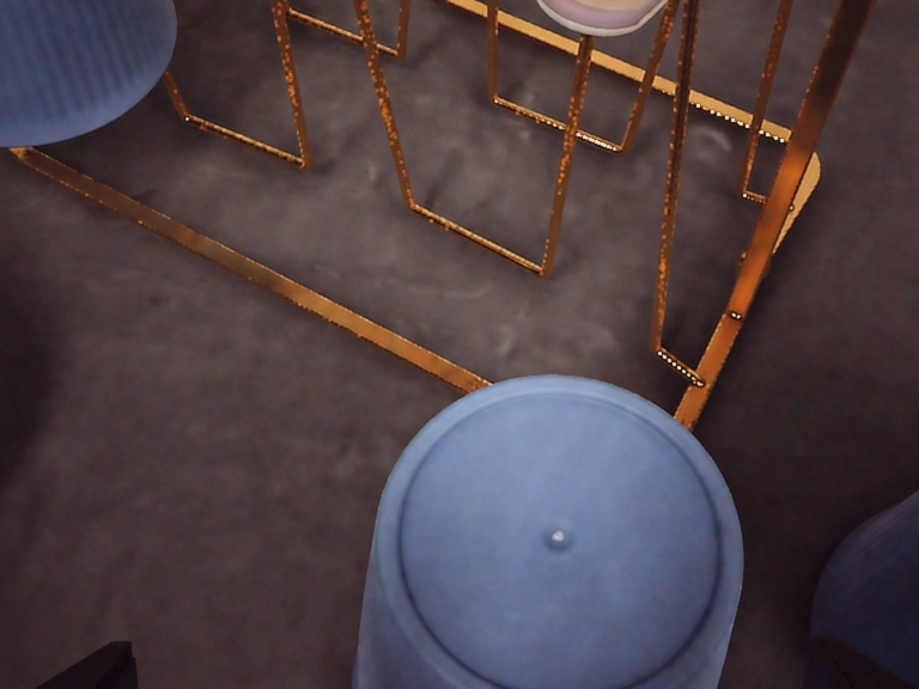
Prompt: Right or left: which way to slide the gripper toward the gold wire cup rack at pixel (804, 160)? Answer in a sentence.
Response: To line up with the gold wire cup rack at pixel (804, 160), the gripper must shift right.

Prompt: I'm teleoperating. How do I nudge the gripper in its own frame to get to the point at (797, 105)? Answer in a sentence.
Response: In the tool frame, the point at (797, 105) is offset from the fingertips by 10.7 centimeters to the right, 4.2 centimeters up and 25.2 centimeters forward.

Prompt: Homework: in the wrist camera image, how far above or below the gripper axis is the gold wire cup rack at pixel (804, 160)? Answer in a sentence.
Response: The TCP, moving up or down in the tool frame to center on the gold wire cup rack at pixel (804, 160), needs to go 4.0 centimeters up.

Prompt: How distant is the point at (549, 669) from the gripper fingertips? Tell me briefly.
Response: The point at (549, 669) sits 3.7 centimeters from the gripper's fingertips.

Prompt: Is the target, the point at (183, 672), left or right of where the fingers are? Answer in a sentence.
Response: In the photo, the point at (183, 672) is found to the left of the gripper.

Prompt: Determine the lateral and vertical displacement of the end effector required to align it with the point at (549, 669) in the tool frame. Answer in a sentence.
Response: The gripper should go 1.1 centimeters to the right and 1.8 centimeters down.

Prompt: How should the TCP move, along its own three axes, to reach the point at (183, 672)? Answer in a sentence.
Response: The gripper should go 6.9 centimeters to the left, 8.1 centimeters down and 12.2 centimeters forward.

